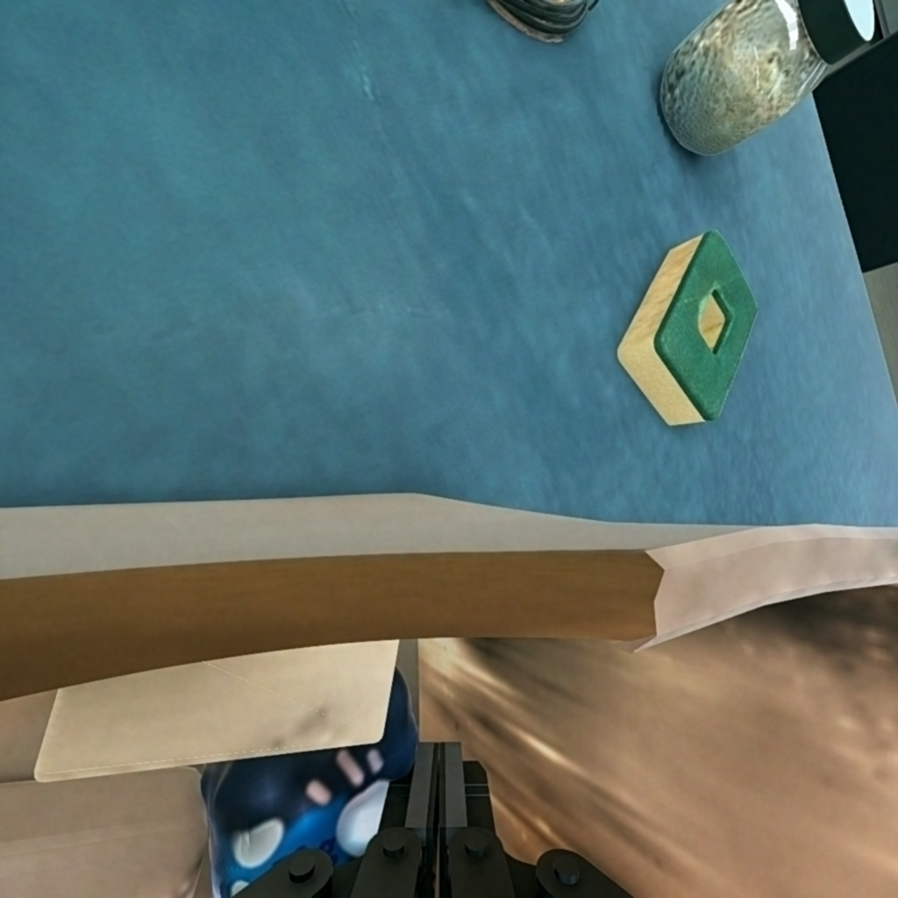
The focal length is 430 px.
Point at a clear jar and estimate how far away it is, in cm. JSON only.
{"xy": [718, 76], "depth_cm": 26.5}
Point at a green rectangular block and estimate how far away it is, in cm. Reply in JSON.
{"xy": [684, 313], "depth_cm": 25.1}
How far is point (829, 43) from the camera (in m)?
0.244
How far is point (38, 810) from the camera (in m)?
0.101
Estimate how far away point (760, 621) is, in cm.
7.8
